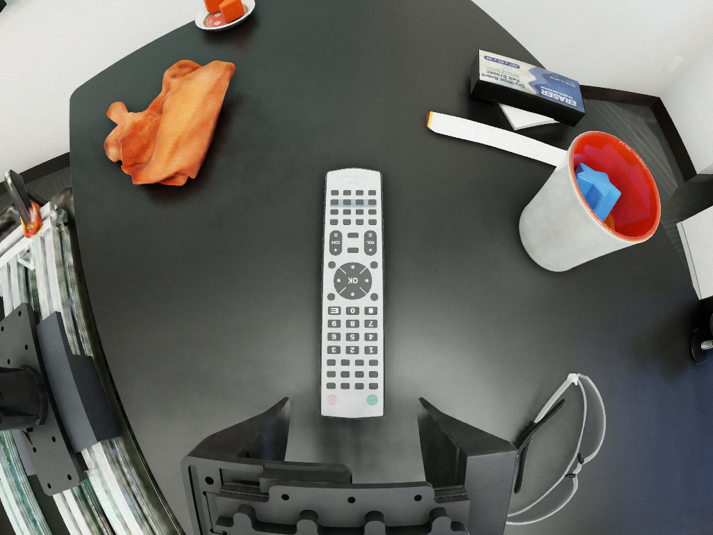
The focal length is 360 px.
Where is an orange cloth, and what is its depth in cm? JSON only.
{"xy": [152, 132], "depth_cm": 31.8}
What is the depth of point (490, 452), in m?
0.110
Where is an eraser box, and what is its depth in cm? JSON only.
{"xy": [548, 101], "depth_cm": 31.1}
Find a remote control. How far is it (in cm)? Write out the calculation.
Location: (350, 331)
Edges: (321, 293), (384, 293)
Span in pixels = 384 - 321 = 63 px
Actual span ~ 4.8 cm
Distance = focal length * actual span / span in pixels = 360 * 4.8 / 63 = 27.4 cm
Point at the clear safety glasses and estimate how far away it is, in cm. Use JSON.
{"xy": [553, 500], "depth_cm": 22.7}
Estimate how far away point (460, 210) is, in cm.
31.3
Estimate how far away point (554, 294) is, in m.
0.292
